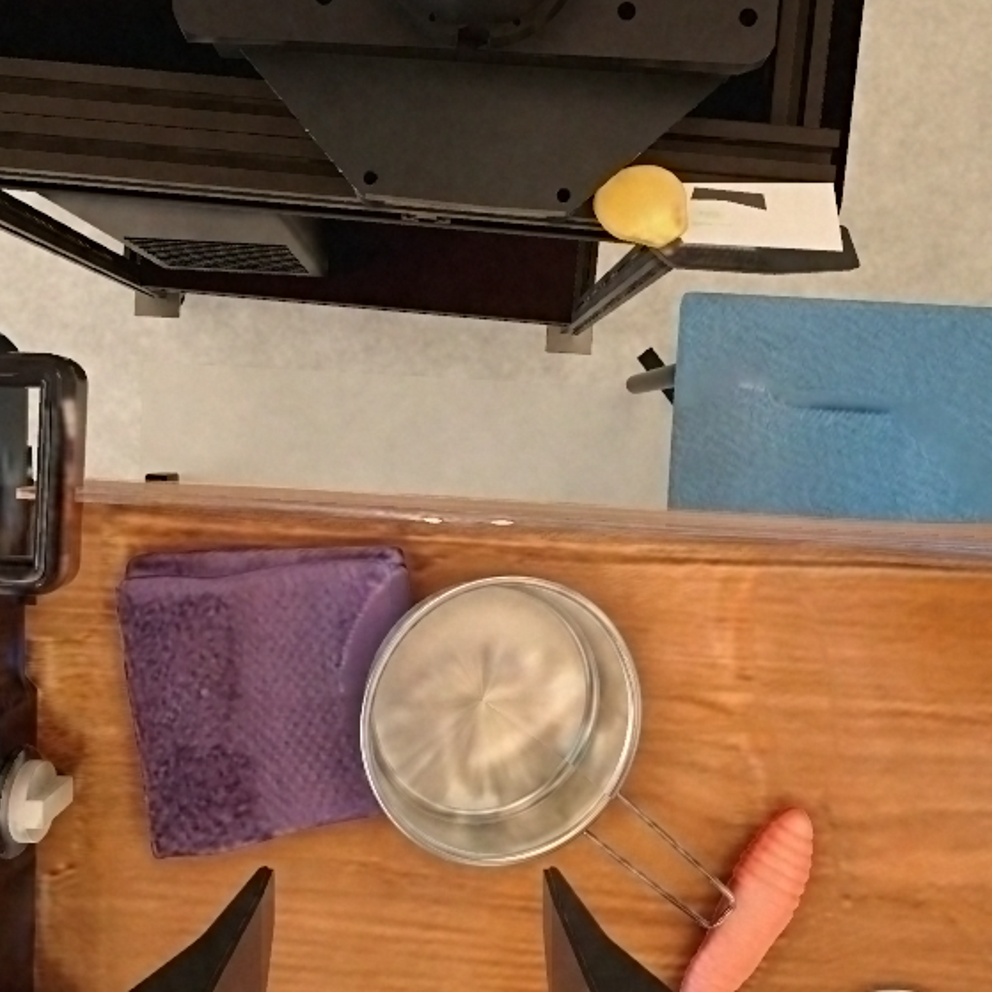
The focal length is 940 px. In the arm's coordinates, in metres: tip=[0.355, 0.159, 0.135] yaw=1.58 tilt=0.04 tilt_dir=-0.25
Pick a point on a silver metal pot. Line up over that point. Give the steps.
Silver metal pot: at (543, 710)
Where the gripper would land: (423, 685)
Error right in the picture ≈ 0.044 m
Error up in the picture ≈ -0.012 m
Picture right, in the arm's axes = (cos(yaw), sin(yaw)) = (cos(1.58), sin(1.58)) = (-0.009, 1.000)
Picture up, in the arm's axes = (-sin(yaw), cos(yaw)) = (-1.000, -0.009)
Move = error right × picture right + error up × picture up = 0.044 × (-0.009, 1.000) + (-0.012) × (-1.000, -0.009) = (0.012, 0.044) m
Target = tip + move = (0.355, 0.159) + (0.012, 0.044) = (0.367, 0.203) m
Length of the move = √(0.012² + 0.044²) = 0.046 m
Lined up already (within 0.02 m)? 0.046 ≥ 0.02, so no
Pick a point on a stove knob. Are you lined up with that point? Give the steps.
Stove knob: at (31, 813)
Where the gripper would land: (423, 685)
Error right in the picture ≈ -0.134 m
Error up in the picture ≈ -0.042 m
Picture right, in the arm's axes = (cos(yaw), sin(yaw)) = (cos(1.58), sin(1.58)) = (-0.009, 1.000)
Picture up, in the arm's axes = (-sin(yaw), cos(yaw)) = (-1.000, -0.009)
Move = error right × picture right + error up × picture up = -0.134 × (-0.009, 1.000) + (-0.042) × (-1.000, -0.009) = (0.043, -0.134) m
Target = tip + move = (0.355, 0.159) + (0.043, -0.134) = (0.398, 0.025) m
Length of the move = √(0.043² + (-0.134)²) = 0.141 m
Lined up (within 0.02 m)? 0.141 ≥ 0.02, so no
